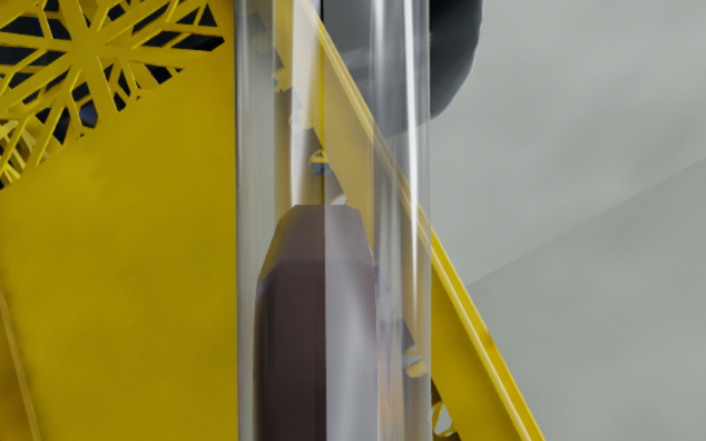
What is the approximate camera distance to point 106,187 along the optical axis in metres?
0.393

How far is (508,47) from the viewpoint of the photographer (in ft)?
6.645

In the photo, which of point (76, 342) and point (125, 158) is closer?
point (76, 342)

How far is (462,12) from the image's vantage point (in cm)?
73.6

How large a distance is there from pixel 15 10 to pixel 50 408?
5.99 inches

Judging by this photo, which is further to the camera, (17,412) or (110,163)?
(110,163)

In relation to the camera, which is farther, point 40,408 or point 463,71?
point 463,71

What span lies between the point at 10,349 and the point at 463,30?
437mm

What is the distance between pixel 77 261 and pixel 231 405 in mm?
74

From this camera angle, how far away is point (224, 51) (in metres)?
0.402

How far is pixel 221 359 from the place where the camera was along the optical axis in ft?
1.142

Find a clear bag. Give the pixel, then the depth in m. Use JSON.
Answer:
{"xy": [391, 320], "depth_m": 0.097}

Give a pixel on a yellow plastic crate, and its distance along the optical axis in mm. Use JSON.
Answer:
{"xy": [124, 215], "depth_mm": 385}

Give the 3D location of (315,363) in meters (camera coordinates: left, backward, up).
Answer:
(0.003, -0.108, -0.011)

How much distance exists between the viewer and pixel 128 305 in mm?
369

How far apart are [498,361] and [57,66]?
383 millimetres

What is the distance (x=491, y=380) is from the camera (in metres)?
0.304

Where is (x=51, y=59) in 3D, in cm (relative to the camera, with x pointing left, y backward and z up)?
(15.2, -67.5, 8.1)

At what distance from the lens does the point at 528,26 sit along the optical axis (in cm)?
200.6
